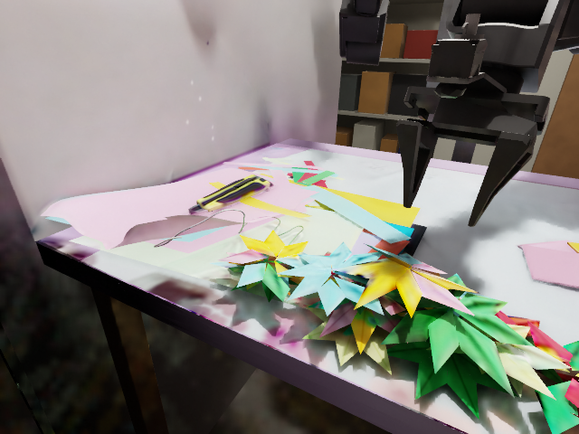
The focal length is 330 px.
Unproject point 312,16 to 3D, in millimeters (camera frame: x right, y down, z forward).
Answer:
(64, -552, 901)

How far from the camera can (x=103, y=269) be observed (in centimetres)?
34.8

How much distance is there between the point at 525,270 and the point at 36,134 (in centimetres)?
58.0

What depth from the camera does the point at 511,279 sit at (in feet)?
1.141

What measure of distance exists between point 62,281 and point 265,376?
798 mm

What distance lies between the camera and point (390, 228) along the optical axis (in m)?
0.426

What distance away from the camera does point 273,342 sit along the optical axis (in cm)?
26.5

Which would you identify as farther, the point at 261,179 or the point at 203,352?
the point at 203,352

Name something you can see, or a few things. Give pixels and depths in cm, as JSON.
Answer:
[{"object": "yellow paper strip", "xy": [285, 212], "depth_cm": 45.2}, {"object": "pink paper square", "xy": [539, 259], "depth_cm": 37.3}, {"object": "green paper star", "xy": [488, 358], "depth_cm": 20.9}, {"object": "light blue paper strip", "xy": [345, 207], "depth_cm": 47.6}]

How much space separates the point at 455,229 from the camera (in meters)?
0.449

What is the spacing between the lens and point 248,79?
0.712 metres

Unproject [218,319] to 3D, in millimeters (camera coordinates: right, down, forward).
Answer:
(-62, 90, 286)

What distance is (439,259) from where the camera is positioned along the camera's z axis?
0.381 m

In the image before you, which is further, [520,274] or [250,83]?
[250,83]

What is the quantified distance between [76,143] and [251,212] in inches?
9.60

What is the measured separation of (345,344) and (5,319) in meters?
0.416

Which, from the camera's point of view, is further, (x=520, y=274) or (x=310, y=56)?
(x=310, y=56)

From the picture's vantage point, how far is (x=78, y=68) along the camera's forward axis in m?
0.407
